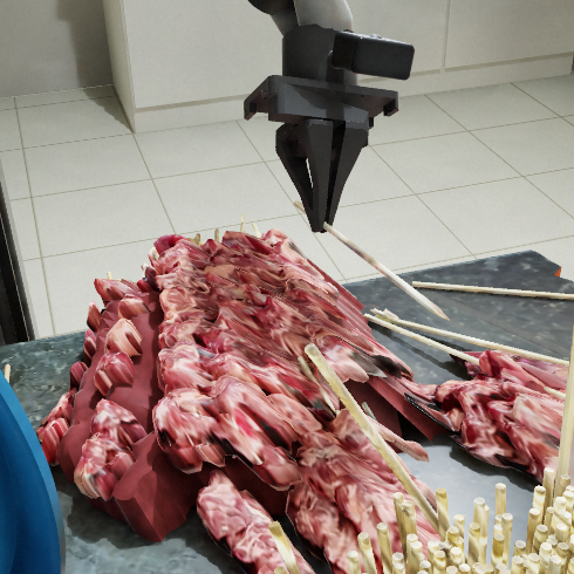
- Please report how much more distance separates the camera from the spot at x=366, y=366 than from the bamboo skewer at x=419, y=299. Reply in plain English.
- 12.9 centimeters.
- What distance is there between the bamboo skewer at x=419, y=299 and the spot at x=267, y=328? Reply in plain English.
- It comes to 17.3 centimeters.
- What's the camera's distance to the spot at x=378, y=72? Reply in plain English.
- Roughly 55.6 centimeters from the viewpoint.
